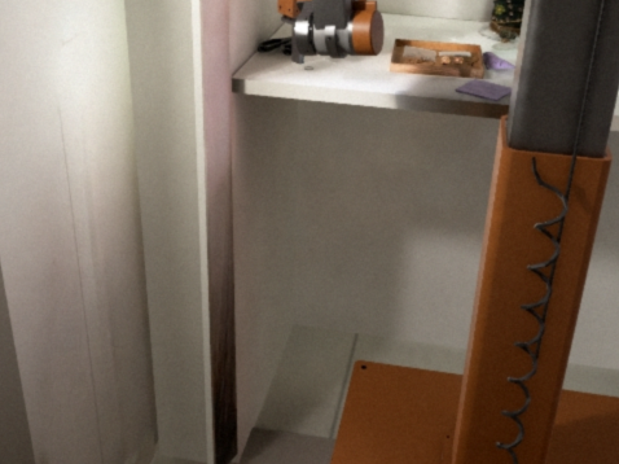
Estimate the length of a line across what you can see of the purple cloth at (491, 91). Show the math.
Physical size ≈ 7.9 cm
Edge pixels: (463, 84), (507, 95)
Size in pixels = √((507 − 463)² + (95 − 84)²) = 45 px
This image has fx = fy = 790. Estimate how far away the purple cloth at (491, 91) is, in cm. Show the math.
Distance from the camera = focal length × physical size / size in pixels = 790 × 7.9 / 45 = 138.7 cm
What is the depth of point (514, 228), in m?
1.072
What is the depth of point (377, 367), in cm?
163.1
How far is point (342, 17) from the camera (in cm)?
107.0
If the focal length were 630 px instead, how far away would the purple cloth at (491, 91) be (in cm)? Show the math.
Distance from the camera = focal length × physical size / size in pixels = 630 × 7.9 / 45 = 110.6 cm
